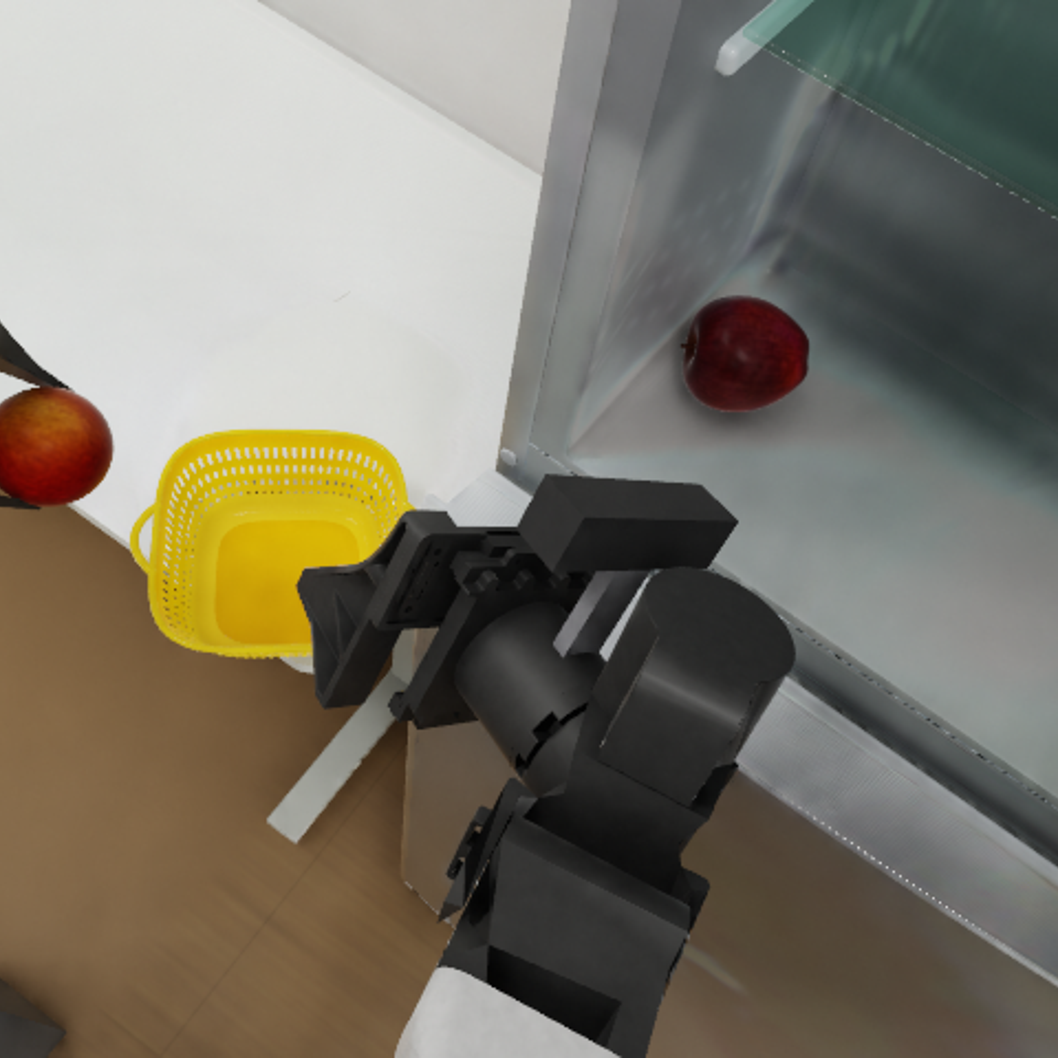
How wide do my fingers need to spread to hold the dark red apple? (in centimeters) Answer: 7.5 cm.
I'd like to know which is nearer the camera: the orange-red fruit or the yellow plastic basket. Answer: The orange-red fruit.
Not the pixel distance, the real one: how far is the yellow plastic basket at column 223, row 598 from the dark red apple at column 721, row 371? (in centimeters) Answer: 49.0 cm.
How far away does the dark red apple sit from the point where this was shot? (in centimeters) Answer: 63.3 cm.
